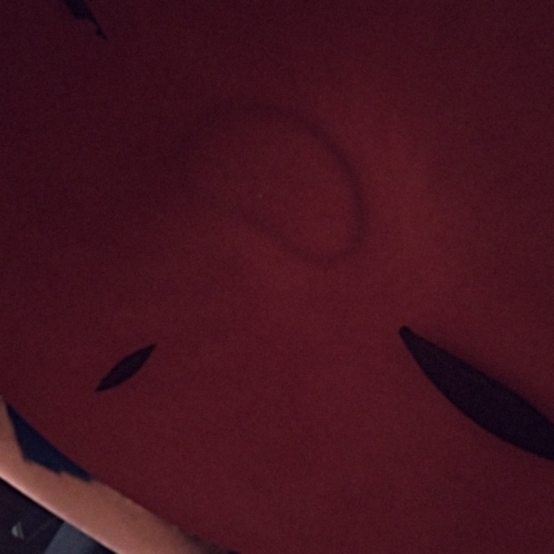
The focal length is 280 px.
Operator: Need the closer of the surface at 363,97 and the surface at 266,113 to the camera.
Robot: the surface at 363,97
Operator: Tell me how far into the scene the surface at 248,467 sits, measured from the camera. Roughly is fine.
Robot: about 6 centimeters
Operator: Going by depth from the camera, is the surface at 91,208 the nearer one relative to the surface at 298,457?
Robot: no
Operator: Find the depth of the surface at 415,280. Roughly is fine.
Robot: about 9 centimeters
Operator: Please report the distance between the lens and the surface at 423,276. Roughly is fine.
Robot: about 9 centimeters
